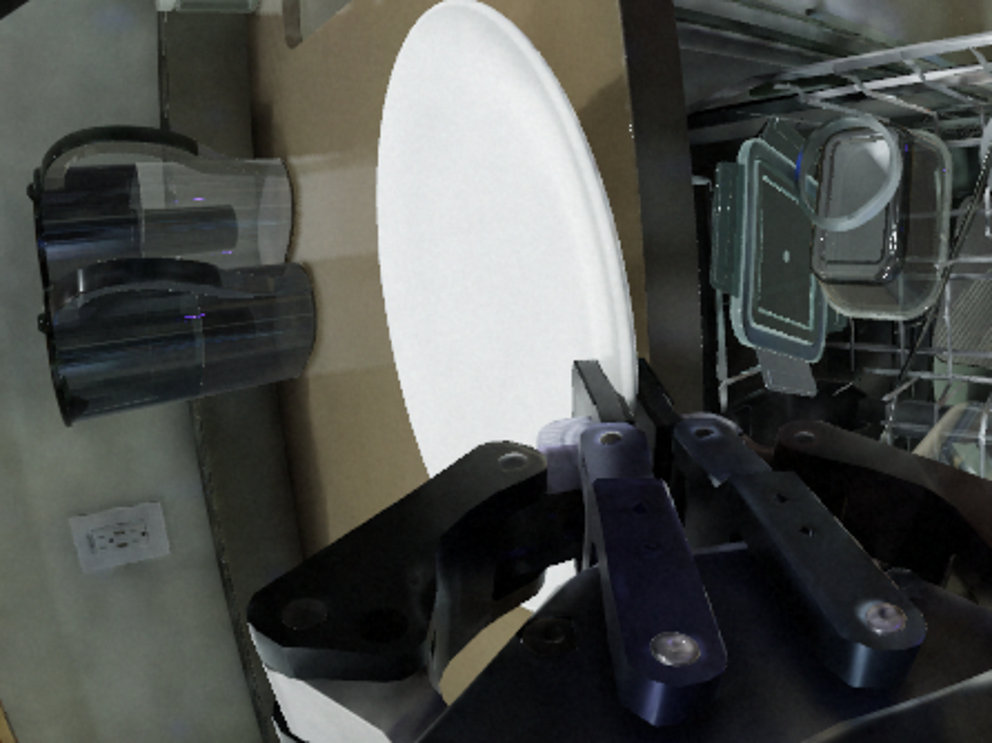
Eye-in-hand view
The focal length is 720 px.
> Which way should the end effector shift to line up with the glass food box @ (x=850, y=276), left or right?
right
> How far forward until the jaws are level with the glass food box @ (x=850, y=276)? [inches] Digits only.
10.5
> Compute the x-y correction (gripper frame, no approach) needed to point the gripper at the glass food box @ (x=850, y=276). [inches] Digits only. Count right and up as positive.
(9.2, -1.8)
